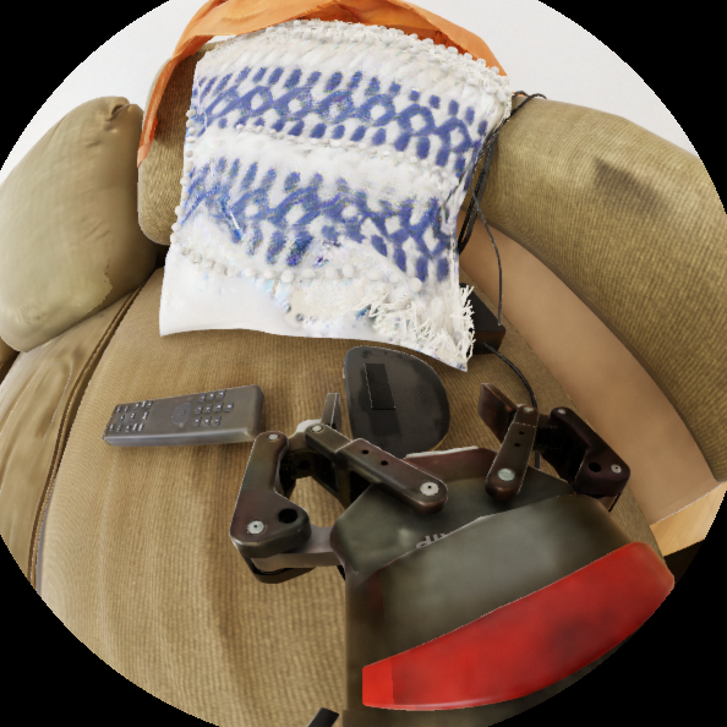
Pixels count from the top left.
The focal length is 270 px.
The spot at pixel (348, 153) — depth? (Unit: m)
0.195

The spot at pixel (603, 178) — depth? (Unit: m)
0.115

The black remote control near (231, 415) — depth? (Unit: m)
0.181

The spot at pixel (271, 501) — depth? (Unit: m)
0.074

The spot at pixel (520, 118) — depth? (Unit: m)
0.184

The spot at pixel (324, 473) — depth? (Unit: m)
0.117

